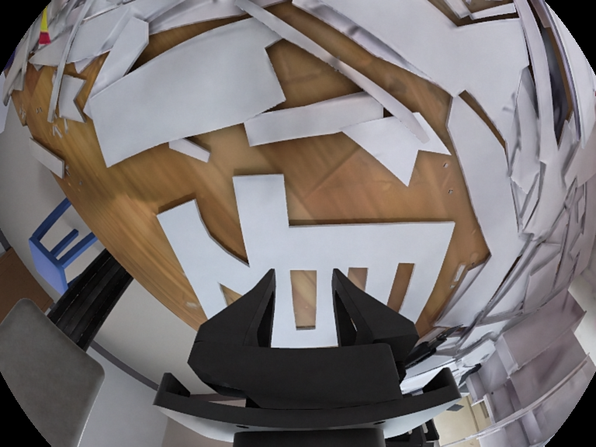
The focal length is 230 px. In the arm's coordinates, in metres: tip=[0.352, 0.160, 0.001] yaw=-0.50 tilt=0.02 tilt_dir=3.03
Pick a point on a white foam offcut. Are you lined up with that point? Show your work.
White foam offcut: pixel (466, 137)
Spot straight below the gripper: (303, 246)
Error right in the image ≈ 0.120 m
Error up in the image ≈ 0.095 m
Image right, in the arm's axes = (cos(yaw), sin(yaw)) = (cos(-0.50), sin(-0.50)) = (0.878, -0.479)
Image up, in the arm's axes = (-sin(yaw), cos(yaw)) = (0.479, 0.878)
Move = error right · image right + error up · image up = 0.120 · (0.878, -0.479) + 0.095 · (0.479, 0.878) = (0.151, 0.026) m
New position = tip + move = (0.352, 0.160) + (0.151, 0.026) = (0.503, 0.186) m
Distance to move = √(0.151² + 0.026²) = 0.153 m
Lined up (within 0.02 m)? 0.153 ≥ 0.02, so no
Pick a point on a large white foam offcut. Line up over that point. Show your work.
Large white foam offcut: pixel (182, 103)
Spot straight below the gripper: (303, 246)
Error right in the image ≈ -0.081 m
Error up in the image ≈ 0.112 m
Image right, in the arm's axes = (cos(yaw), sin(yaw)) = (cos(-0.50), sin(-0.50)) = (0.878, -0.479)
Image up, in the arm's axes = (-sin(yaw), cos(yaw)) = (0.479, 0.878)
Move = error right · image right + error up · image up = -0.081 · (0.878, -0.479) + 0.112 · (0.479, 0.878) = (-0.017, 0.137) m
New position = tip + move = (0.352, 0.160) + (-0.017, 0.137) = (0.335, 0.297) m
Distance to move = √((-0.017)² + 0.137²) = 0.138 m
Lined up before moving (within 0.02 m)? 0.138 ≥ 0.02, so no
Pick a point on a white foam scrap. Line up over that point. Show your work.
White foam scrap: pixel (74, 111)
Spot straight below the gripper: (303, 246)
Error right in the image ≈ -0.207 m
Error up in the image ≈ 0.134 m
Image right, in the arm's axes = (cos(yaw), sin(yaw)) = (cos(-0.50), sin(-0.50)) = (0.878, -0.479)
Image up, in the arm's axes = (-sin(yaw), cos(yaw)) = (0.479, 0.878)
Move = error right · image right + error up · image up = -0.207 · (0.878, -0.479) + 0.134 · (0.479, 0.878) = (-0.118, 0.217) m
New position = tip + move = (0.352, 0.160) + (-0.118, 0.217) = (0.234, 0.377) m
Distance to move = √((-0.118)² + 0.217²) = 0.247 m
Lined up before moving (within 0.02 m)? 0.247 ≥ 0.02, so no
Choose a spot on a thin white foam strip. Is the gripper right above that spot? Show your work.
Thin white foam strip: pixel (393, 105)
Spot straight below the gripper: (303, 246)
Error right in the image ≈ 0.055 m
Error up in the image ≈ 0.108 m
Image right, in the arm's axes = (cos(yaw), sin(yaw)) = (cos(-0.50), sin(-0.50)) = (0.878, -0.479)
Image up, in the arm's axes = (-sin(yaw), cos(yaw)) = (0.479, 0.878)
Move = error right · image right + error up · image up = 0.055 · (0.878, -0.479) + 0.108 · (0.479, 0.878) = (0.100, 0.068) m
New position = tip + move = (0.352, 0.160) + (0.100, 0.068) = (0.452, 0.228) m
Distance to move = √(0.100² + 0.068²) = 0.121 m
Lined up (within 0.02 m)? 0.121 ≥ 0.02, so no
